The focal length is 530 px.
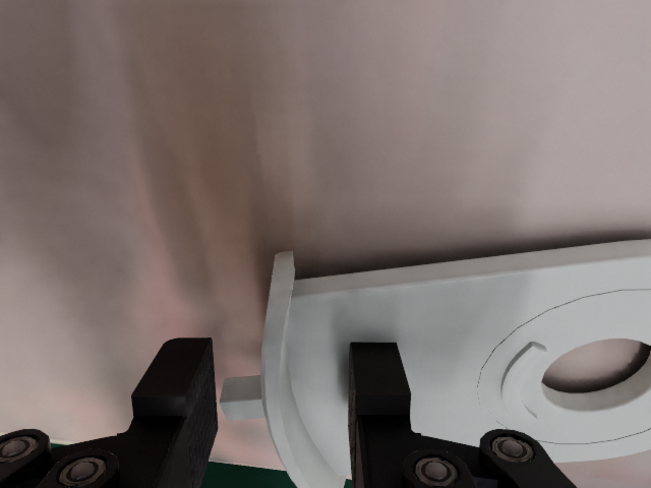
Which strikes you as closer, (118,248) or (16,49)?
(16,49)

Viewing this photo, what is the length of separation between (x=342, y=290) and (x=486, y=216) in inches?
1.01

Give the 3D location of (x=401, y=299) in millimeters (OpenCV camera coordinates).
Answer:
(12, 9, 82)

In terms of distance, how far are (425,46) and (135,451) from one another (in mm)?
64

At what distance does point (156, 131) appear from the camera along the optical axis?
0.08 metres

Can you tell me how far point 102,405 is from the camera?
13.3 cm

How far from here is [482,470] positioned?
0.209 feet

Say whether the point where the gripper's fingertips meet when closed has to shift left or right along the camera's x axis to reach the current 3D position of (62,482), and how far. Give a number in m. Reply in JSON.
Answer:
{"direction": "left", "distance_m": 0.021}

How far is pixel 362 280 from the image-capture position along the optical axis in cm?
8.3

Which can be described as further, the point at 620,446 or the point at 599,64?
the point at 620,446

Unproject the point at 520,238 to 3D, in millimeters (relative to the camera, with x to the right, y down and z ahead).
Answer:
(31, -1, 86)

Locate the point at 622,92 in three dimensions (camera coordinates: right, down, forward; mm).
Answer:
(39, -20, 70)

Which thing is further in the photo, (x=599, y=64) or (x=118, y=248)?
(x=118, y=248)

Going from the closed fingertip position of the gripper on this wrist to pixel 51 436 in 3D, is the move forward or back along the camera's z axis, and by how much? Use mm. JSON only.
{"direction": "forward", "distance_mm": 55}

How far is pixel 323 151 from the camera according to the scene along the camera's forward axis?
81mm

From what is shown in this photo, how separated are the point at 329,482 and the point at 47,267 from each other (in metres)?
0.07

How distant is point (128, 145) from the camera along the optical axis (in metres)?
0.08

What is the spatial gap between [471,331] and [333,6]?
5.3cm

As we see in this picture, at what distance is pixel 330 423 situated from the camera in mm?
103

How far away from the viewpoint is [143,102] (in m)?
0.08

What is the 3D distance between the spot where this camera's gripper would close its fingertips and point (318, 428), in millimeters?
18

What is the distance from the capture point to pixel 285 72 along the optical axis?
0.07 metres

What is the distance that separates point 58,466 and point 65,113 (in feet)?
0.17

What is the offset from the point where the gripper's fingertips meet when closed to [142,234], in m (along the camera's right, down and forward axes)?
(-0.025, -0.027, 0.005)
